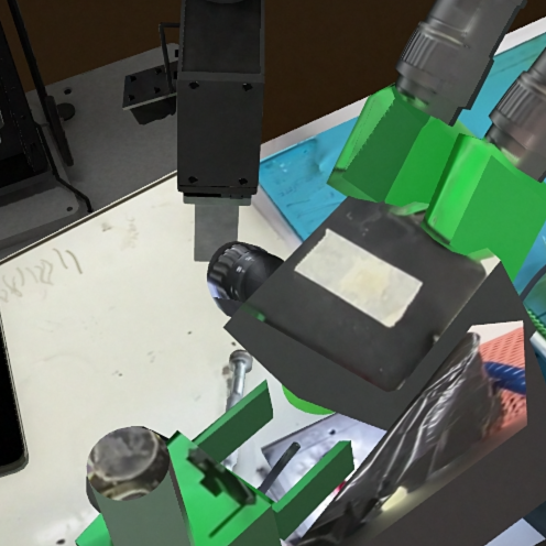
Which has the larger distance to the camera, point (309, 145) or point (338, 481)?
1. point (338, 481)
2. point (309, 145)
2
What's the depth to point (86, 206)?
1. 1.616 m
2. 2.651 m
1
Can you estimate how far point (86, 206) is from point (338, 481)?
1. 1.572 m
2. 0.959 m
2
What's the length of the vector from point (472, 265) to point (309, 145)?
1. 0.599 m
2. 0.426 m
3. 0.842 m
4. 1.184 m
2
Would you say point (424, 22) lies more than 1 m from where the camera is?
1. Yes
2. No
2
